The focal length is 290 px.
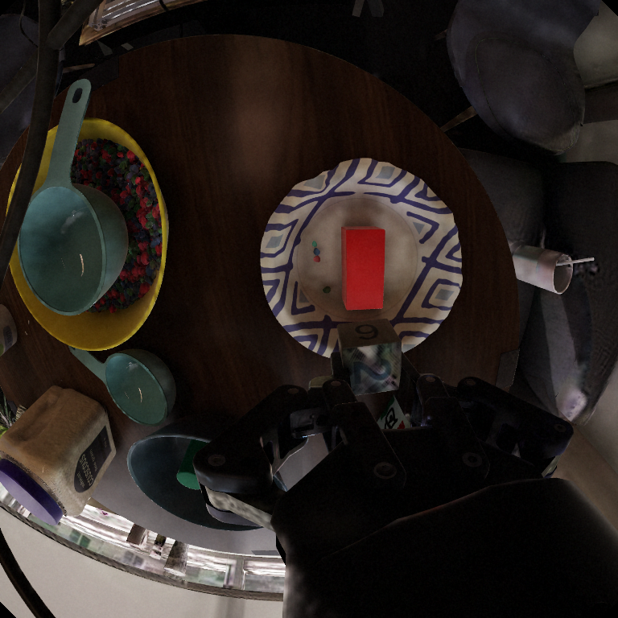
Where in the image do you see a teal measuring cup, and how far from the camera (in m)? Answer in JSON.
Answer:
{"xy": [64, 268], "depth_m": 0.178}

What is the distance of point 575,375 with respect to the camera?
2.479 ft

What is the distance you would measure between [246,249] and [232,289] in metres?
0.04

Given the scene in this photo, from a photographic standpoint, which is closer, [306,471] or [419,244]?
[419,244]

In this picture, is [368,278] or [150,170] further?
[368,278]

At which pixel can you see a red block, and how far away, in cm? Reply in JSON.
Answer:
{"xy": [355, 244], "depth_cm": 19.7}

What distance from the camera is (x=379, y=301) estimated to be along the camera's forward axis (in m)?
0.21

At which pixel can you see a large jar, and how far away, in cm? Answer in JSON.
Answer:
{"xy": [76, 438], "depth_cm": 22.3}

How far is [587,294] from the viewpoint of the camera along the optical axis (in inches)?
26.97

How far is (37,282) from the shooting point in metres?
0.15

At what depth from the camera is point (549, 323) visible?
88.9 centimetres

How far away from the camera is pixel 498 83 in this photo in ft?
1.98

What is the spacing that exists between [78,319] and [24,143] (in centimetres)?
22.2

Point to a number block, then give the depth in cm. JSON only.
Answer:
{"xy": [380, 369], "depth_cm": 14.3}

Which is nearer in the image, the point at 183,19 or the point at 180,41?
the point at 180,41

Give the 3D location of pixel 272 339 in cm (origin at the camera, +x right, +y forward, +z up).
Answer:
(-3.2, 25.6, -2.7)

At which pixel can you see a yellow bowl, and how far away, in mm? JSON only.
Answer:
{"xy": [128, 320], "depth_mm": 195}

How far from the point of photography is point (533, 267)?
0.80 m

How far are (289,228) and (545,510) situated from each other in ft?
0.66

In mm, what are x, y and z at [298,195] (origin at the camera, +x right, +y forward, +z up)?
(-7, 182, 74)

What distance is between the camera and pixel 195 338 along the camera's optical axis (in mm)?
255

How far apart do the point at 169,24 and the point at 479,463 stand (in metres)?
0.77

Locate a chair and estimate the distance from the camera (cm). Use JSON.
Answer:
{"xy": [547, 97], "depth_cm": 59.8}
